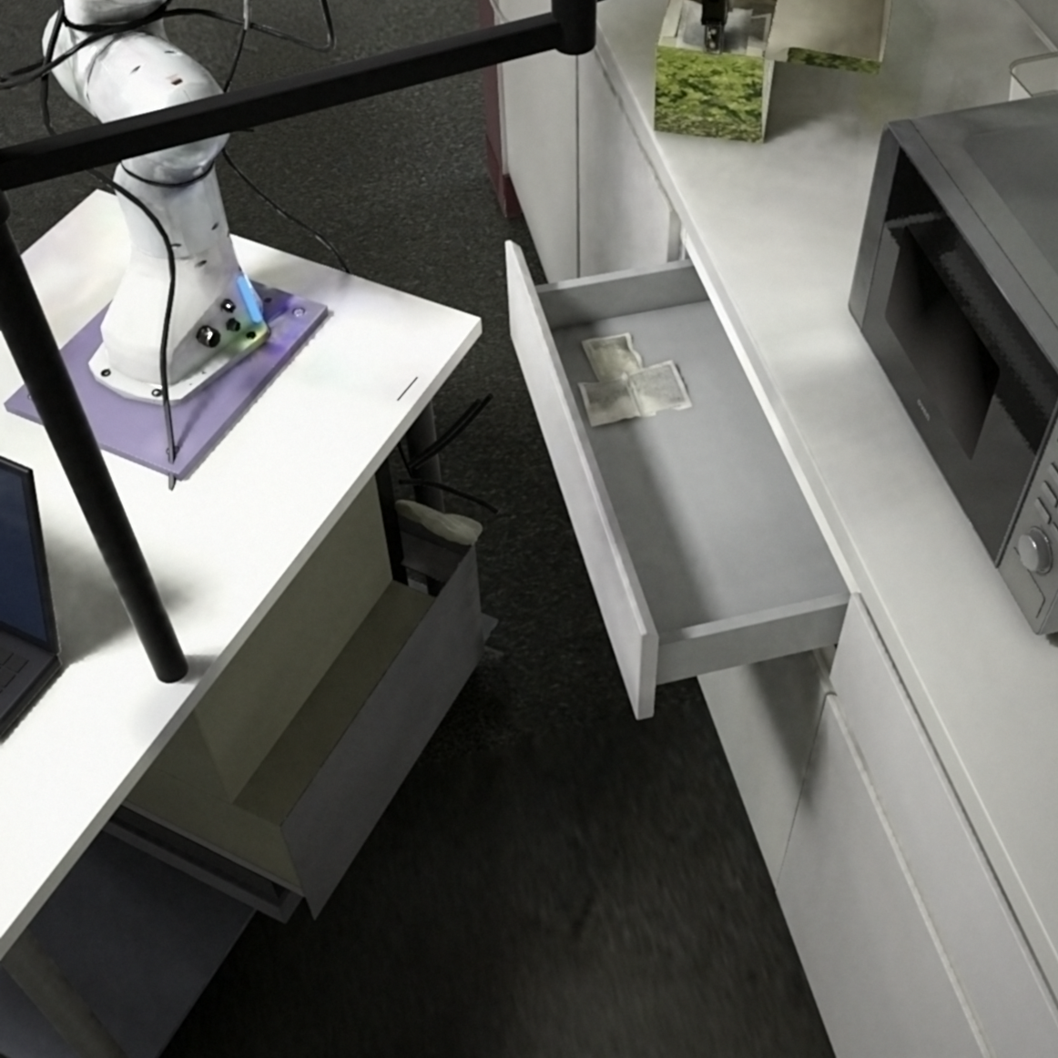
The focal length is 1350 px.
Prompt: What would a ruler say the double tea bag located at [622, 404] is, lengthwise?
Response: around 0.4 feet

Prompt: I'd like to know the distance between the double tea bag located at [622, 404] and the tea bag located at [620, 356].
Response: around 0.3 feet

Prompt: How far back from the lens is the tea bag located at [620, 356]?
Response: around 5.5 feet

